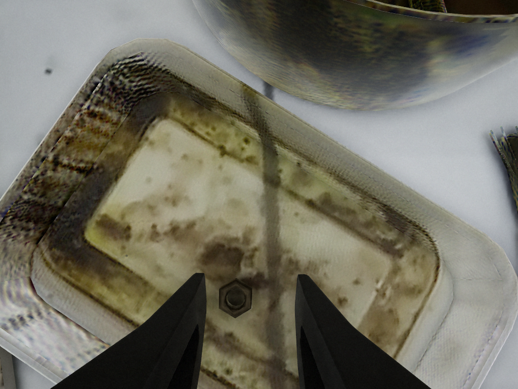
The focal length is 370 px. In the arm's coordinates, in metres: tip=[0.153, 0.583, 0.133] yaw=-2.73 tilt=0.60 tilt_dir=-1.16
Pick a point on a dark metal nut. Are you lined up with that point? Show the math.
Dark metal nut: at (234, 284)
Where the gripper would land, going straight down: (252, 275)
Offset right in the image ≈ -0.007 m
Offset up in the image ≈ -0.003 m
Image right, in the arm's axes = (cos(yaw), sin(yaw)) = (cos(-2.73), sin(-2.73)) = (-0.916, -0.400)
Image up, in the arm's axes = (-sin(yaw), cos(yaw)) = (0.400, -0.916)
Move = offset right × image right + offset up × image up = -0.007 × (-0.916, -0.400) + (-0.003) × (0.400, -0.916) = (0.005, 0.006) m
Target = tip + move = (0.153, 0.583) + (0.005, 0.006) = (0.158, 0.589) m
Distance to move = √(0.005² + 0.006²) = 0.008 m
Lined up (within 0.02 m)? 0.008 < 0.02, so yes
